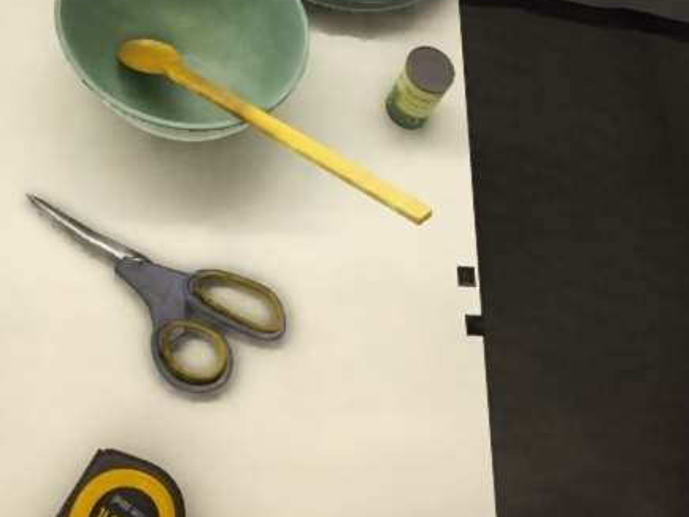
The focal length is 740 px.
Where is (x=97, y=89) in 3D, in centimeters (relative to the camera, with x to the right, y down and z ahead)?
(-15.7, -10.9, 49.8)

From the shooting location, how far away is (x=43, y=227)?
1.809 feet

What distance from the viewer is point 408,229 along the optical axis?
24.21 inches

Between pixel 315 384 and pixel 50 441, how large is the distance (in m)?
0.177

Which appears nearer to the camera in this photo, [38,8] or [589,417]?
[38,8]

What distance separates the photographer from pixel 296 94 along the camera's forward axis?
634 mm

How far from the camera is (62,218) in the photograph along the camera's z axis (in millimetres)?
548

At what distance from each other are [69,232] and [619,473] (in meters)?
1.209

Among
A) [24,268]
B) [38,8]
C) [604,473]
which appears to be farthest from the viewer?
[604,473]

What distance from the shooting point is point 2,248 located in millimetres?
541

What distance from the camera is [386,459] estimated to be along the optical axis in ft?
1.798

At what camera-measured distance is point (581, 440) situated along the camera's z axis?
4.620 ft

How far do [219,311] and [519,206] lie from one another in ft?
3.672

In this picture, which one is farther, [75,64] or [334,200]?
[334,200]

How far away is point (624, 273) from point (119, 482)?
132.6 cm

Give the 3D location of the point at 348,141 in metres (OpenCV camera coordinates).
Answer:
(0.004, -0.099, 0.630)

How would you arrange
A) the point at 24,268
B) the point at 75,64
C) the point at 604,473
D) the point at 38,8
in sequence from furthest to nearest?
1. the point at 604,473
2. the point at 38,8
3. the point at 24,268
4. the point at 75,64

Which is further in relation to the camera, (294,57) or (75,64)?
(294,57)

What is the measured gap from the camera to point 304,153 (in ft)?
1.548

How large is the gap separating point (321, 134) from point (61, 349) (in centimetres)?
25.9

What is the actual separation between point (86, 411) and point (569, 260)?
121.3cm

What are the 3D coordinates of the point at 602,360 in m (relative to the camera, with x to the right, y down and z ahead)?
(0.531, 0.211, 1.476)

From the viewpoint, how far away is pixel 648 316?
1.536 m
